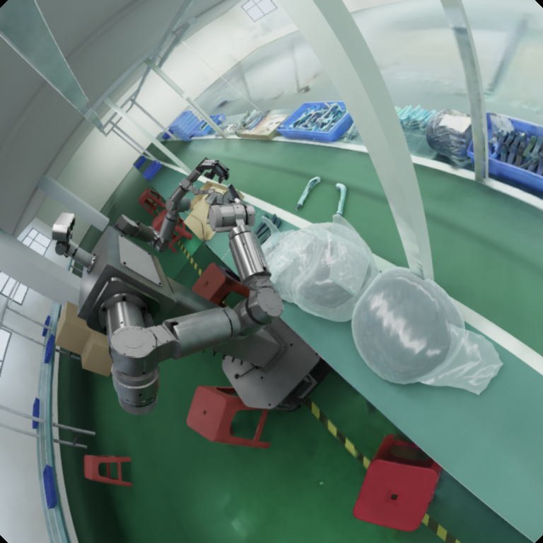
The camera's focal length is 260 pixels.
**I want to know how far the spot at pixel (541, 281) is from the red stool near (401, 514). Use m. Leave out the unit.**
0.840

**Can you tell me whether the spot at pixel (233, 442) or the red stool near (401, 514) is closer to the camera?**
red stool near (401, 514)

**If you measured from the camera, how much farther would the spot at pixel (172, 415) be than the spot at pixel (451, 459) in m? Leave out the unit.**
1.578

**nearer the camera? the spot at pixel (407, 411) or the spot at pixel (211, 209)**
spot at pixel (407, 411)

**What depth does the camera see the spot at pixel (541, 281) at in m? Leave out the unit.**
0.406

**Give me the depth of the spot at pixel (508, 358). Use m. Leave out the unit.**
0.395

